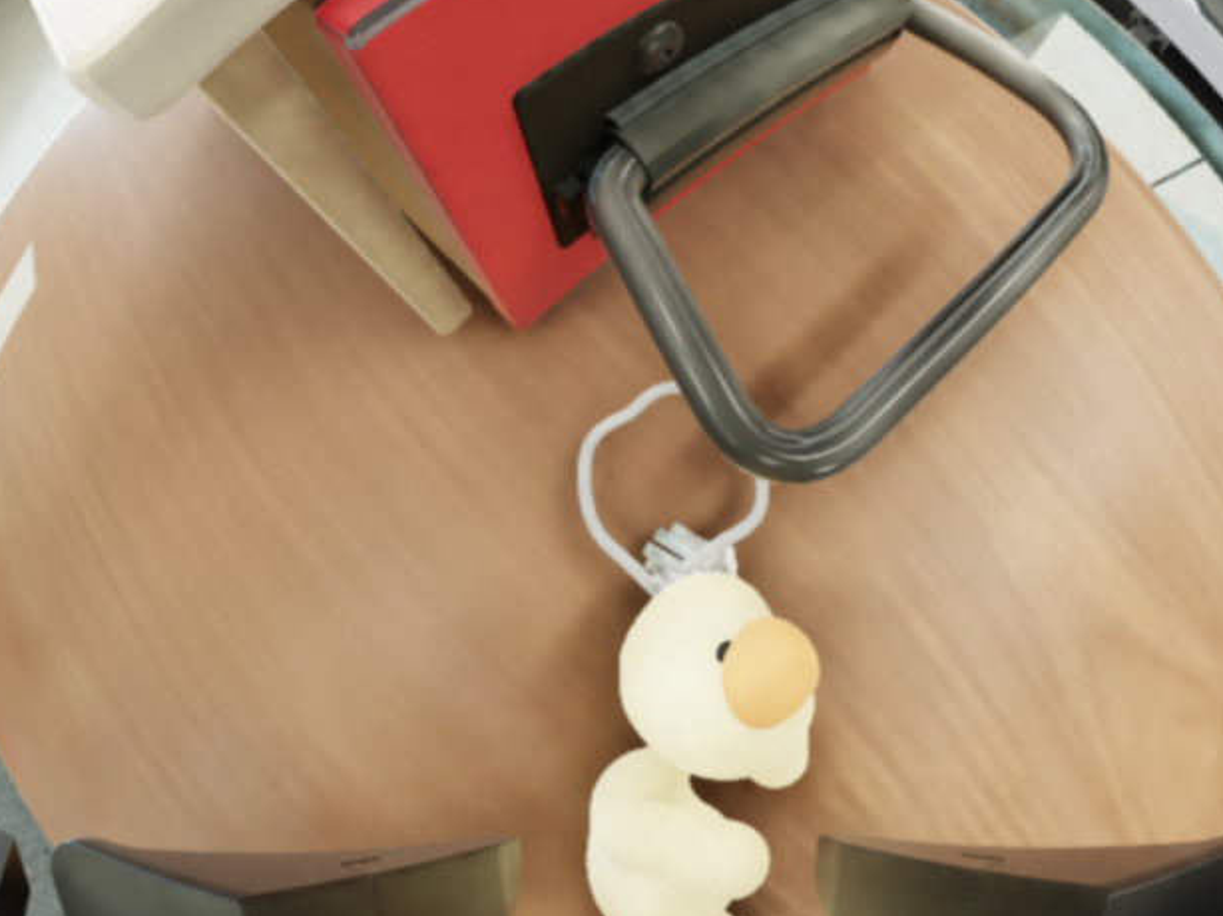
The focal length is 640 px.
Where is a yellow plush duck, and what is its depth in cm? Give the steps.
Location: (662, 887)
Endpoints: (623, 706), (814, 701)
Size in pixels = sqrt((814 - 623)**2 + (706 - 701)**2) = 191 px
Physical size ~ 3.0 cm
Distance from the camera = focal length * physical size / size in pixels = 640 * 3.0 / 191 = 10.1 cm
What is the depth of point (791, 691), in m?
0.084
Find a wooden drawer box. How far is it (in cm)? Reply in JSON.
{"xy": [144, 60], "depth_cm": 2.7}
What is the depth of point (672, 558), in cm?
11.7
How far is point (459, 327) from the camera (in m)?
0.125
